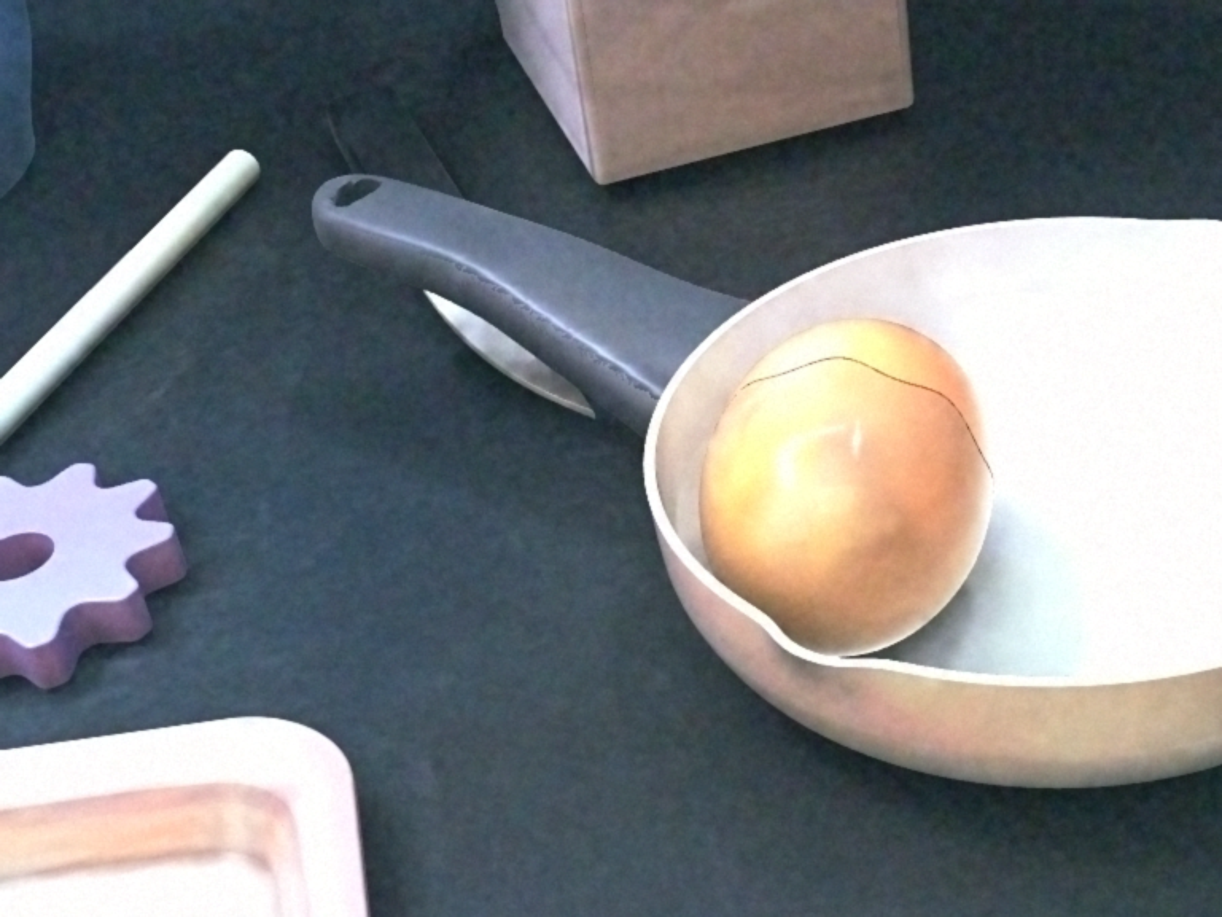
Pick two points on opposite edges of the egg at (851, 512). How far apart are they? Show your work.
True span ~ 4.1 cm
Edges: (705, 457), (975, 560)
Apparent span = sqrt((975 - 705)**2 + (560 - 457)**2) = 289 px
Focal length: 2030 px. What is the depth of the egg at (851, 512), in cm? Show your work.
Depth = focal length * true span / apparent span = 2030 * 4.1 / 289 = 28.8 cm
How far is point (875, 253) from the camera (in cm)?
34.0
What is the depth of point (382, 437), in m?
0.373
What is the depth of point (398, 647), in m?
0.322
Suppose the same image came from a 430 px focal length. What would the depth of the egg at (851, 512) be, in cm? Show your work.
Depth = focal length * true span / apparent span = 430 * 4.1 / 289 = 6.1 cm
